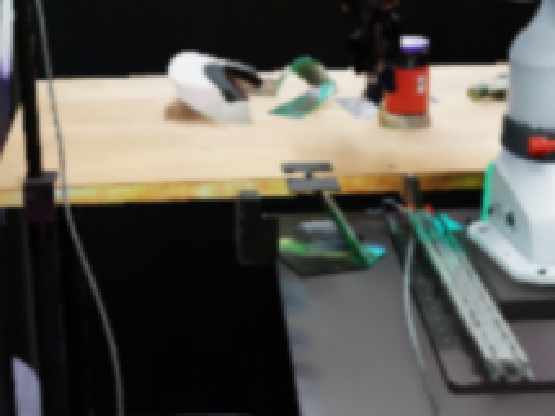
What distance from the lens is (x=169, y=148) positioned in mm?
1894

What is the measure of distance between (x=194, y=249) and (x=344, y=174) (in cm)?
98.7

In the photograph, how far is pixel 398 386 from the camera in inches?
48.40

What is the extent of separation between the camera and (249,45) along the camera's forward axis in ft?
8.414

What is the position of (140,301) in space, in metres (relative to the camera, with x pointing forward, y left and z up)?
(2.756, 0.296, -0.201)

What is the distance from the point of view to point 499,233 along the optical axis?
1.449 metres

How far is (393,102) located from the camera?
196.1cm

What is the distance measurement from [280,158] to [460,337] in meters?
0.607

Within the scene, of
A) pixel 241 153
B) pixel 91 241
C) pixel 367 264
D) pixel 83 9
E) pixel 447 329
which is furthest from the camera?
pixel 91 241

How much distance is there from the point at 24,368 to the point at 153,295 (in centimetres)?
52.9

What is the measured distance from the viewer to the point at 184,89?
2.003 metres

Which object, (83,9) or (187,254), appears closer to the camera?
(83,9)

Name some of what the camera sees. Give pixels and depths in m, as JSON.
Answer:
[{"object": "vr headset", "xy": [231, 91], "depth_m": 2.000}]

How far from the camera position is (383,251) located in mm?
1534

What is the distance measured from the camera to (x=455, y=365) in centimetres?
124.1

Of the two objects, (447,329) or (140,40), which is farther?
(140,40)

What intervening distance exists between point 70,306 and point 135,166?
62.5cm

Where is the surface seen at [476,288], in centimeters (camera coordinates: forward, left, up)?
(137.4, -21.2, -8.5)
